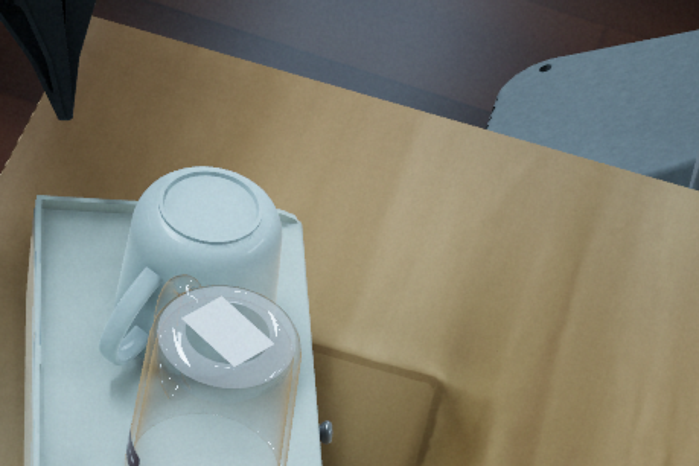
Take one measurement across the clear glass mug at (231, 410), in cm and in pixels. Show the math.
Actual size ≈ 7.1 cm
Edges: (137, 392), (292, 423)
Size in the image = sqrt((292 - 137)^2 + (423 - 392)^2) = 158 px
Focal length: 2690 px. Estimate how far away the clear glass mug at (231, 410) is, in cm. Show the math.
Distance from the camera = focal length * actual size / size in the image = 2690 * 7.1 / 158 = 120.9 cm
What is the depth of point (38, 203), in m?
1.37
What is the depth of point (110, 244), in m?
1.37
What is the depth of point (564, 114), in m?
2.17
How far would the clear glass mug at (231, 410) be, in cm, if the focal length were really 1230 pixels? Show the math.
Distance from the camera = focal length * actual size / size in the image = 1230 * 7.1 / 158 = 55.3 cm
